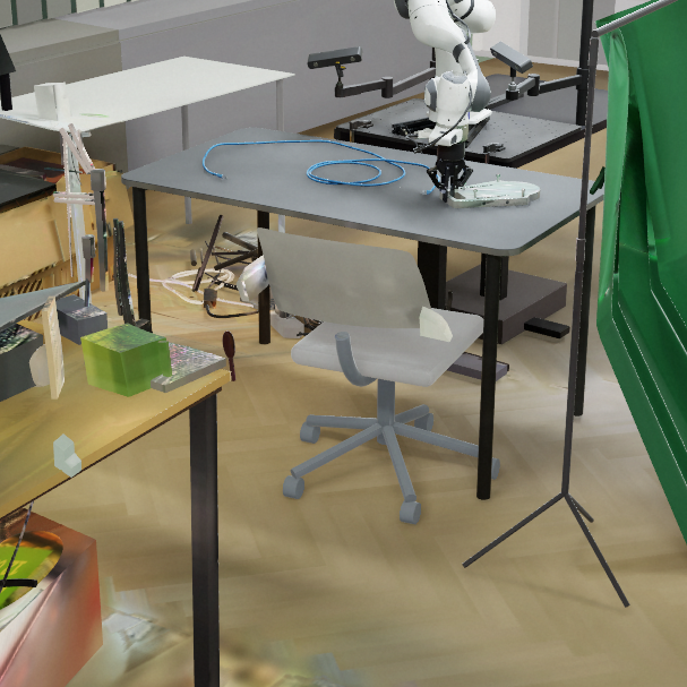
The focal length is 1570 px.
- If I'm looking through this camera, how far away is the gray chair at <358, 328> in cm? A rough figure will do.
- 437 cm
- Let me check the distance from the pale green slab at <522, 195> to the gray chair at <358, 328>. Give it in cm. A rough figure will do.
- 59 cm
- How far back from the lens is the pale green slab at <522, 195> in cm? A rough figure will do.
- 439 cm
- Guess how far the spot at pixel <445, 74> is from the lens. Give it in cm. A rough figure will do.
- 427 cm
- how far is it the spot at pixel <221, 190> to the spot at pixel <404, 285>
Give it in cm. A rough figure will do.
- 85 cm
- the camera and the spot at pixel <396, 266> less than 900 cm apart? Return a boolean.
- true
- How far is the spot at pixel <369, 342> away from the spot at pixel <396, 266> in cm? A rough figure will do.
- 44 cm
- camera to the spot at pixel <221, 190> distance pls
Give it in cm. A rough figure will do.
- 454 cm
